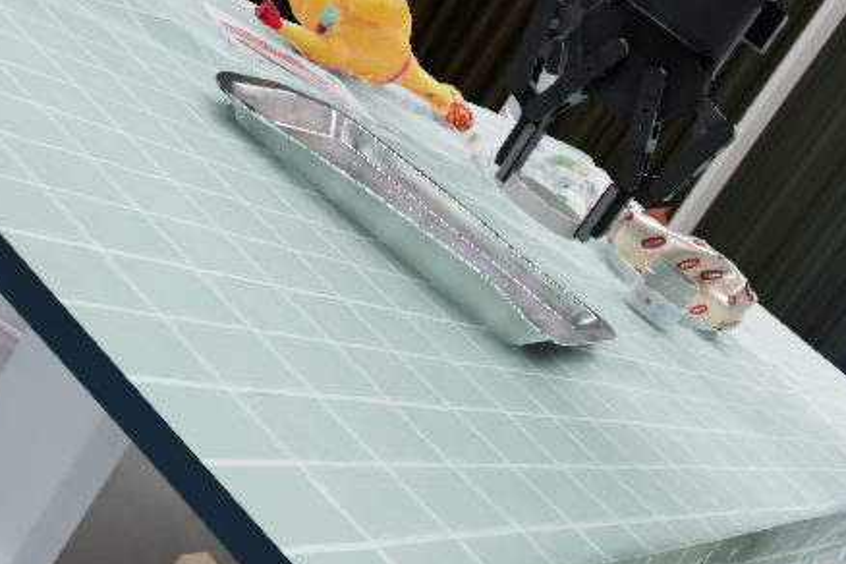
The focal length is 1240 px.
i wonder if the jar seen at x=659, y=310 is wider than 90 millimeters
Yes or no?
No
